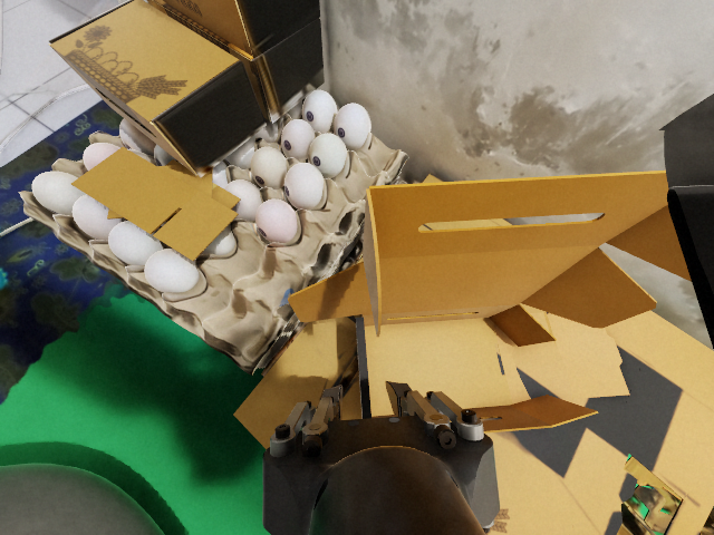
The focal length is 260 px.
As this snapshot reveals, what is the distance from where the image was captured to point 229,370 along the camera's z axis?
410mm

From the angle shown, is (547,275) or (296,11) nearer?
(547,275)

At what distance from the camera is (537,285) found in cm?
19.8

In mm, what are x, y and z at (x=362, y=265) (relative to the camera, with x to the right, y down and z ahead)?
(3, -1, 153)

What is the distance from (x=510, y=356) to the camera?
0.890ft

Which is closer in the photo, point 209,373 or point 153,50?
point 153,50

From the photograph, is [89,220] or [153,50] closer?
[153,50]

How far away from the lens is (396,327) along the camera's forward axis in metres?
0.280

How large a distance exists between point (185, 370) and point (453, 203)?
470 millimetres

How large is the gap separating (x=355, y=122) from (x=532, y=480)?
39.9 centimetres

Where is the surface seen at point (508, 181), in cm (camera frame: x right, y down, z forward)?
(5.7, -3.3, 9.8)

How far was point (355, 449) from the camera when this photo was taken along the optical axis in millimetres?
103

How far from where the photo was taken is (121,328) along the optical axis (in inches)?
16.76

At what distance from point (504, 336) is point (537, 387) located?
0.181 feet

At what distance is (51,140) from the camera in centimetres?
55.3

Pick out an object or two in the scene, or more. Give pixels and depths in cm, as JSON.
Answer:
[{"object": "brown cardboard box", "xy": [549, 260], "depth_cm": 16.4}, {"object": "slotted cardboard divider", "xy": [126, 171], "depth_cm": 24.7}]

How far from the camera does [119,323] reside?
1.404ft

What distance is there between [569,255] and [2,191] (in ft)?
2.966
